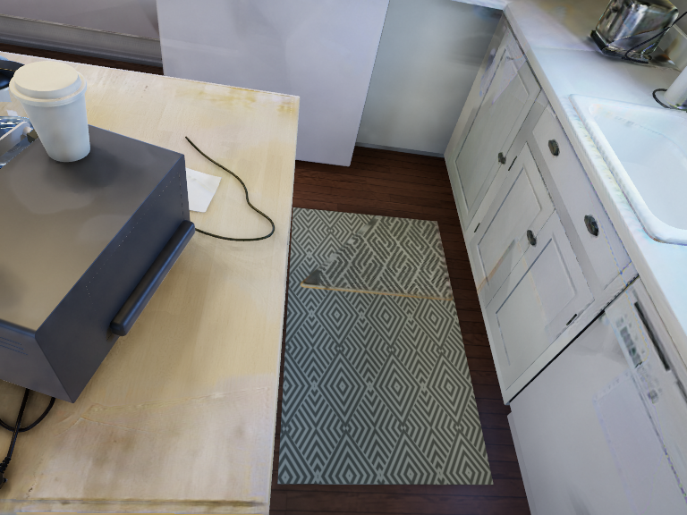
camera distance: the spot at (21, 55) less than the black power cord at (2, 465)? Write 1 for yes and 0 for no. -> 0
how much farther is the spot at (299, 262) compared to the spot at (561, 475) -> It's 686 mm deeper.
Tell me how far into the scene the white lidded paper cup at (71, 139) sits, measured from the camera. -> I'd estimate 678 mm.
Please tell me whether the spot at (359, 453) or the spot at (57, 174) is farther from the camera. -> The spot at (359, 453) is further away.
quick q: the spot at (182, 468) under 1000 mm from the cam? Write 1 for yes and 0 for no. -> 1
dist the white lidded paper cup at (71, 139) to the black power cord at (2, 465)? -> Just about 434 mm.
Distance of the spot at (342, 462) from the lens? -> Close to 1547 mm.
